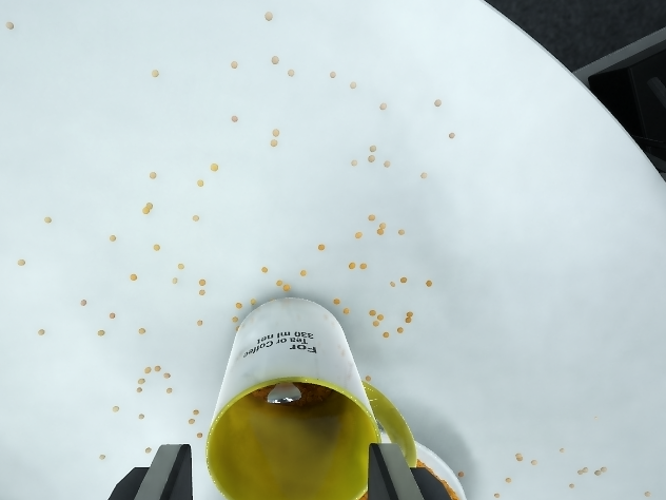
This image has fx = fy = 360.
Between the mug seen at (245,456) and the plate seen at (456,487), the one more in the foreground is the mug.
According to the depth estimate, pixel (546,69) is 23.5 centimetres from the camera.
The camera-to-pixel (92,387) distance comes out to 24.9 centimetres.
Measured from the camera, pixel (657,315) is 29.5 centimetres away.
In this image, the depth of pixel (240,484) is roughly 18.2 centimetres.
